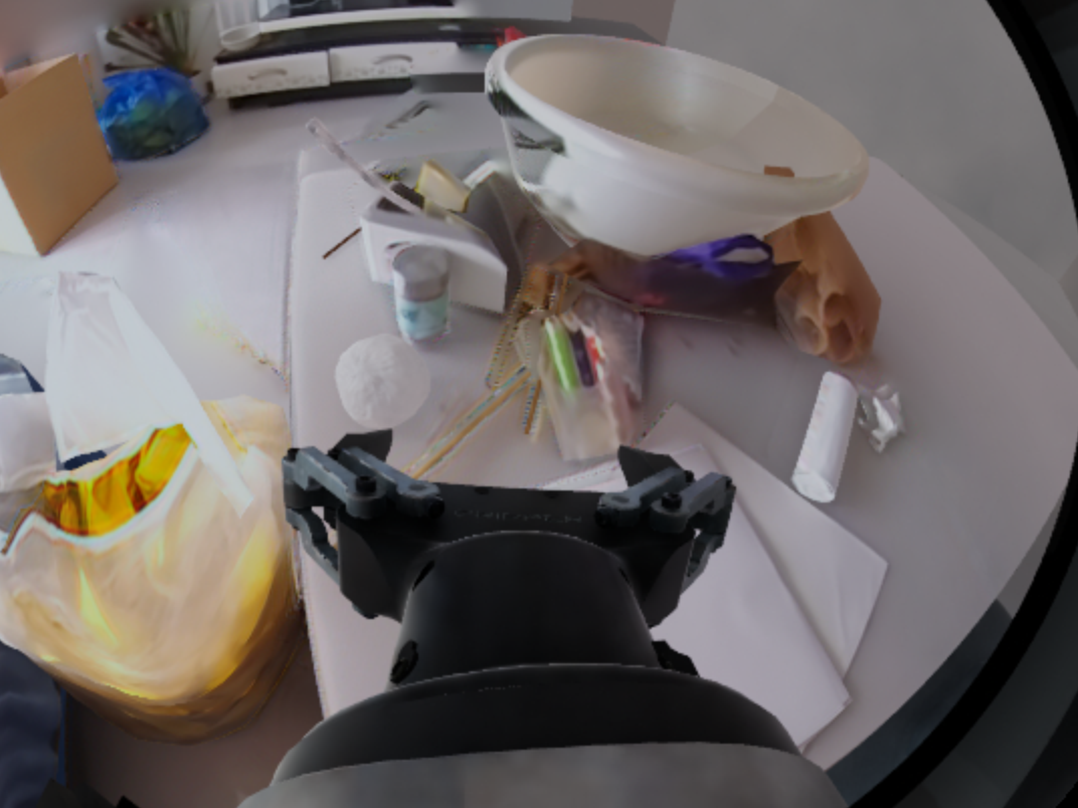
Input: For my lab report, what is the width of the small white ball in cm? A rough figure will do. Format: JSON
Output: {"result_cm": 6}
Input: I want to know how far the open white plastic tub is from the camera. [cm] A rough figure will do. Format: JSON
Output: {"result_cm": 66}
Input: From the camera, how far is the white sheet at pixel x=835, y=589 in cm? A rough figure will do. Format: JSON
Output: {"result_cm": 29}
